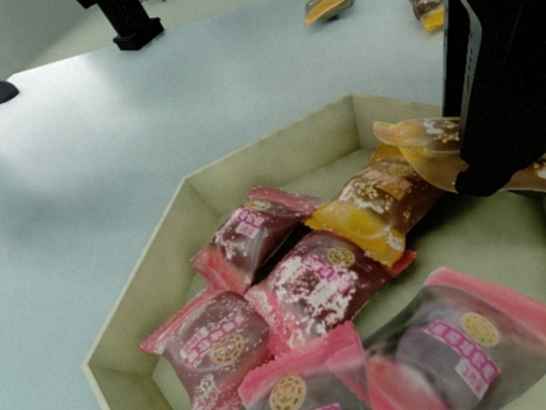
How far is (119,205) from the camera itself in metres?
0.312

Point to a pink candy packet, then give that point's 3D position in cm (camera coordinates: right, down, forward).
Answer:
[217, 353], at (-2.2, 5.8, 15.1)

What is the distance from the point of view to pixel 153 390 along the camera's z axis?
0.179 m

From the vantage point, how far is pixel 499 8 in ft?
0.266

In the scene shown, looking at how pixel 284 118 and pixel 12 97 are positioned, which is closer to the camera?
pixel 284 118

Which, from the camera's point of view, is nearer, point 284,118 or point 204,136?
point 284,118

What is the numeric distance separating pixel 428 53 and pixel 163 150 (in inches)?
9.24

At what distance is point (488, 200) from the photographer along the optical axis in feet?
0.601

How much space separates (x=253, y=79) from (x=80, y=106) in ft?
0.928

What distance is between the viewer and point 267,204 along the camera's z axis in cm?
20.0

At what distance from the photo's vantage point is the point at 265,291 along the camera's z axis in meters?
0.172

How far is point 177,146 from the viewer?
0.340m

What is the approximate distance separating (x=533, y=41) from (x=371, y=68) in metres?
0.229

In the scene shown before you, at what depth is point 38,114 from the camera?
565mm

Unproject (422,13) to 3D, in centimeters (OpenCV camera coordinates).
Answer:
(12.1, -15.6, 31.0)

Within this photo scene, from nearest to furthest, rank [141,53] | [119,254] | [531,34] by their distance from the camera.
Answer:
[531,34], [119,254], [141,53]

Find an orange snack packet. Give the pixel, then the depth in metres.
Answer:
(425,156), 0.118 metres

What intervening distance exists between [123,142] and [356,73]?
239 millimetres

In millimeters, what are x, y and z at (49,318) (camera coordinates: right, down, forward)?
(-149, 75, 253)
